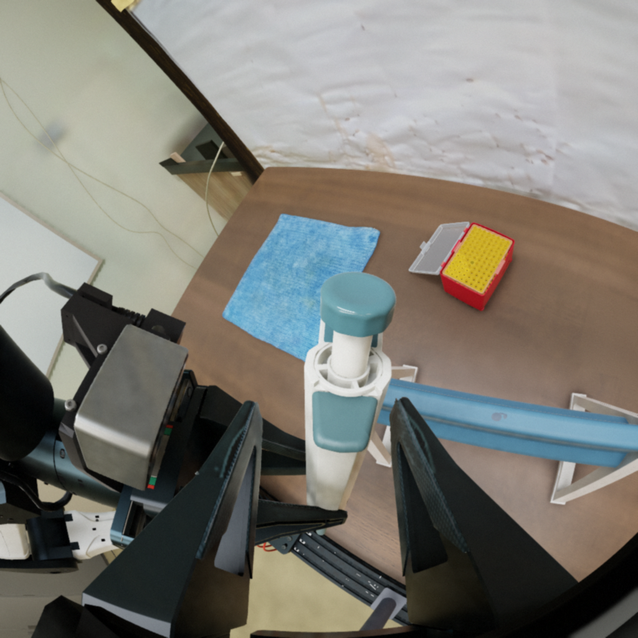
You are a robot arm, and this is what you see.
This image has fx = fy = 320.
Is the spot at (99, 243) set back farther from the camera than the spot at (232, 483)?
yes
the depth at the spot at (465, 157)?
approximately 0.552 m
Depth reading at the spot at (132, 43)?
approximately 0.969 m
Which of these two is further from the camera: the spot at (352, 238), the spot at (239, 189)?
the spot at (239, 189)
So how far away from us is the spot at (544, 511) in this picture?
approximately 0.331 m
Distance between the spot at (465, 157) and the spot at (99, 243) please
approximately 1.556 m
